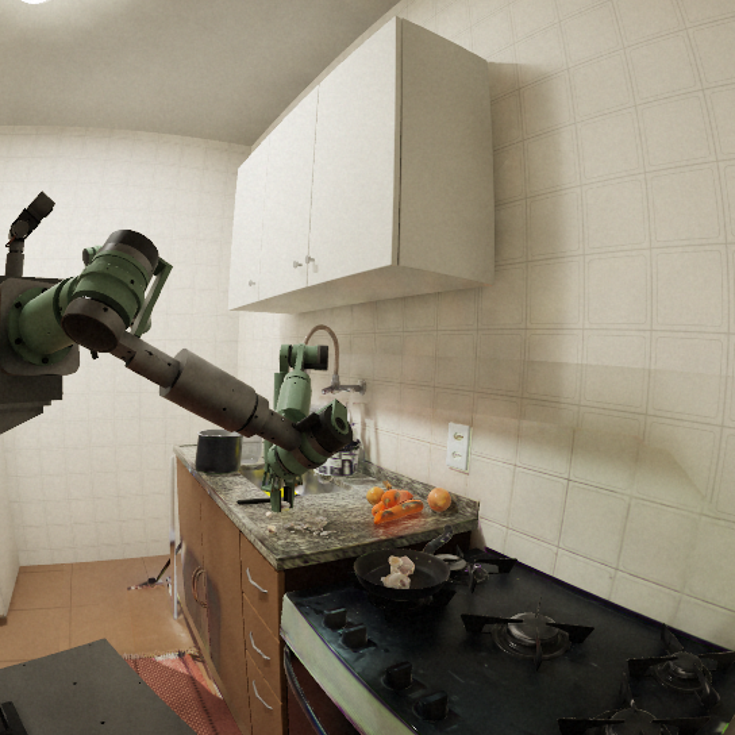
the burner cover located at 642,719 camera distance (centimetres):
40.5
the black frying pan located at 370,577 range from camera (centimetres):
83.4
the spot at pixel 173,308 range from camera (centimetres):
257.5
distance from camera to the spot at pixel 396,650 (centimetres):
64.7
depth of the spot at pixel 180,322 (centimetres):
260.0
